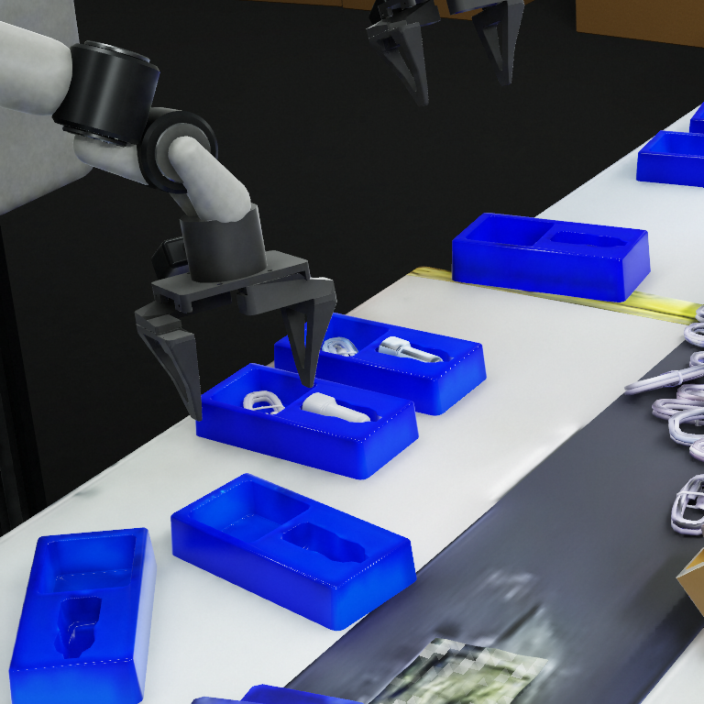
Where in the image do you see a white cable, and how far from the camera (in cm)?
[679,524], 122.0 cm

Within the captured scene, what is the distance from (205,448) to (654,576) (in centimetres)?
39.0

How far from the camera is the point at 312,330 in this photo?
4.257ft

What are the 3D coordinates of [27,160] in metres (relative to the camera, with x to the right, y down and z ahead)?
(-0.301, -0.177, 1.627)

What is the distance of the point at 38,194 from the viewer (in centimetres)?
165.5

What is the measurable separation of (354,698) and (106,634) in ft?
0.532

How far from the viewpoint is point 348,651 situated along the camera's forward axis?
112.8 centimetres

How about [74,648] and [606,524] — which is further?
[606,524]

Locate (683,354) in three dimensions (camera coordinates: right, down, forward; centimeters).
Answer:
(27.9, 0.2, 148.3)

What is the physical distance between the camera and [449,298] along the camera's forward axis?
63.97 inches

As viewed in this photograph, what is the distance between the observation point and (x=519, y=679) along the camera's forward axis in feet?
3.554

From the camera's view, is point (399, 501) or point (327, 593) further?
point (399, 501)

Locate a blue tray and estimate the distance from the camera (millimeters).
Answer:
[90, 647], 1132 millimeters

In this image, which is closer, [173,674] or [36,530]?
[173,674]

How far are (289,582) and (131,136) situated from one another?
1.056 feet

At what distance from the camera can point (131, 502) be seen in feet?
4.341

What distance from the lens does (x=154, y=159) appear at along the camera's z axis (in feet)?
3.994

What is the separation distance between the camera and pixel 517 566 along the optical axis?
1.203 meters

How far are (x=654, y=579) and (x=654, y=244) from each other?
0.596 metres
